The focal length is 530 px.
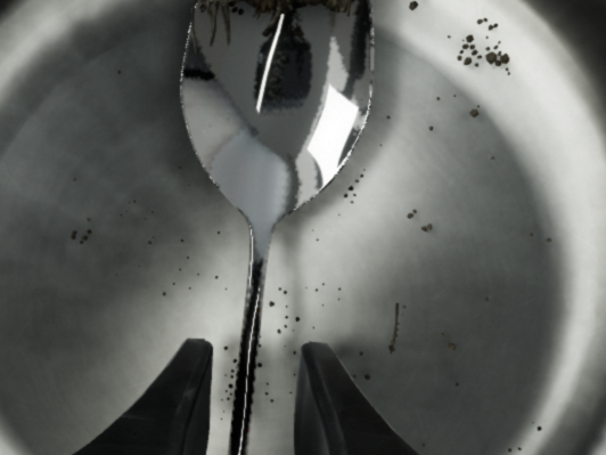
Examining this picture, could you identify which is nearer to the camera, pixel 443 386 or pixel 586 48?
pixel 586 48

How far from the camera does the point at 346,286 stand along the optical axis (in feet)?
0.425

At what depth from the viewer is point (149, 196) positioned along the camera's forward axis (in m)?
0.122

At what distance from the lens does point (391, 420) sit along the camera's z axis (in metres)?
0.137

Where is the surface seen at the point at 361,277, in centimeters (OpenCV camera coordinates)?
(1.4, 1.2, 12.9)

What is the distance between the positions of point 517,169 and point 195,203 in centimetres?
7.5

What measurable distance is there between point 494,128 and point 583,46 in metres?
0.023

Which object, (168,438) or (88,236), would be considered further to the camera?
(88,236)

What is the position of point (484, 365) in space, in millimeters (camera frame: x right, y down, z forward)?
(45, 34, 136)

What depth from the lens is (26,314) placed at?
125 mm

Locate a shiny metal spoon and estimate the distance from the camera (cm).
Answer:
(313,95), 11.7 cm

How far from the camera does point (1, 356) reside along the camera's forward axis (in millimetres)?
127

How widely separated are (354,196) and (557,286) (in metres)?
0.054

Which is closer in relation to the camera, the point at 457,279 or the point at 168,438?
the point at 168,438

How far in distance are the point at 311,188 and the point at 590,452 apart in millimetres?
94

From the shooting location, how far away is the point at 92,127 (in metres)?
0.118

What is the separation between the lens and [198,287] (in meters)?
0.127

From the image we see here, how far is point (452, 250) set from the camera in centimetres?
12.9
